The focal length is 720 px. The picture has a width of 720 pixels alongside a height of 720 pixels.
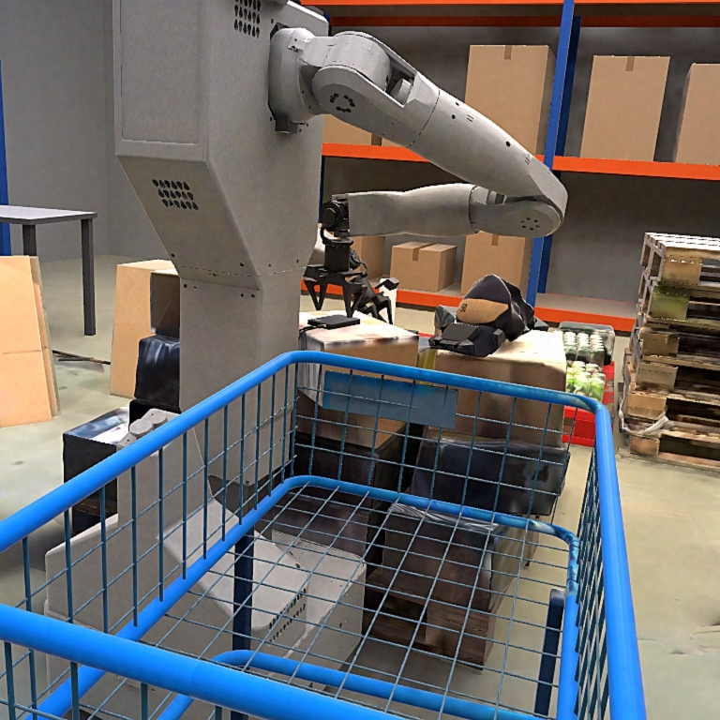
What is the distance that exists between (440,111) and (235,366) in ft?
1.92

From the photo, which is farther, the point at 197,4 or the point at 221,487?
the point at 221,487

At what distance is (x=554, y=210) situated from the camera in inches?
52.63

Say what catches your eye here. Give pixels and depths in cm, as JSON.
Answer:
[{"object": "blue cart", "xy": [622, 632], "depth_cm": 49.2}, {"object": "power bank", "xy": [326, 323], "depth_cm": 160.2}, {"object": "dark cap", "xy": [489, 320], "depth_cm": 172.7}]

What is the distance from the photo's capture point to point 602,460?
31.33 inches

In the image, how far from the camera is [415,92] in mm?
1205

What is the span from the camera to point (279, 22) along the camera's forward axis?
1218 mm

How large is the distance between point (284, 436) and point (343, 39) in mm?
654

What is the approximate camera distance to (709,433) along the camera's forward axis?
9.615ft

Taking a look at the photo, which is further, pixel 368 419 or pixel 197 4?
pixel 368 419

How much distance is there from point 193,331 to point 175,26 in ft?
1.78

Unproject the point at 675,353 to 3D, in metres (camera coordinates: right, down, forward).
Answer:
(1.277, -0.025, 2.926)

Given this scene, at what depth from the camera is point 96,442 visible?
203.7 cm

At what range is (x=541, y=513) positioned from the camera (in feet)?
5.62

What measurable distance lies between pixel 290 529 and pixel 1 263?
78.03 inches

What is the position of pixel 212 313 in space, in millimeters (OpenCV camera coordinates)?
(-278, -87, 1360)

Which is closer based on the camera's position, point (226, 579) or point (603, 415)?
point (603, 415)

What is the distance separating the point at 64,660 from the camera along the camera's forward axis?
4.529ft
